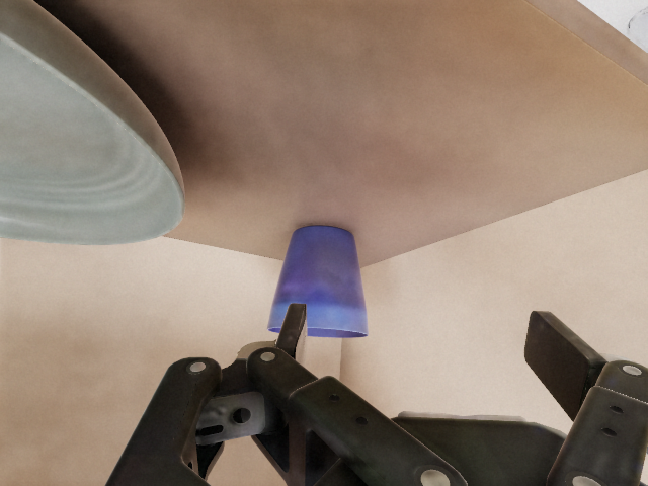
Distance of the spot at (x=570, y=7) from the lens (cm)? Around 13.1 centimetres.
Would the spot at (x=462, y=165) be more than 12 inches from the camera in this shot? No.
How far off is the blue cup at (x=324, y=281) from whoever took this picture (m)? Around 0.279 metres.
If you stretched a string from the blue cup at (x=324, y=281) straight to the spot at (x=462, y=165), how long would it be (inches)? Around 4.8 inches.
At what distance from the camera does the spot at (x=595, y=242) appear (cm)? Around 21.3 centimetres.
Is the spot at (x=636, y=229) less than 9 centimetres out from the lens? No.
